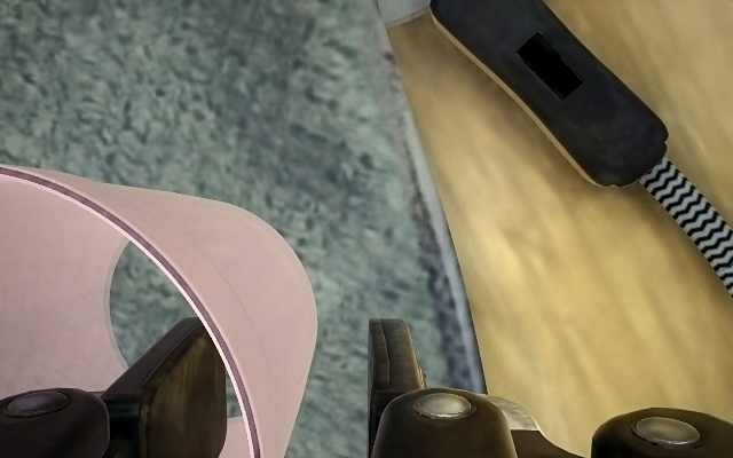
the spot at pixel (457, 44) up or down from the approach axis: Up.
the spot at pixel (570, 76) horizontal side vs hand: Right.
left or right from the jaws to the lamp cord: Right.
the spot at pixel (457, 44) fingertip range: 8 cm.
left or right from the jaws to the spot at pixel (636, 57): Right.
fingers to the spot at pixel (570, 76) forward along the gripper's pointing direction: 3 cm.
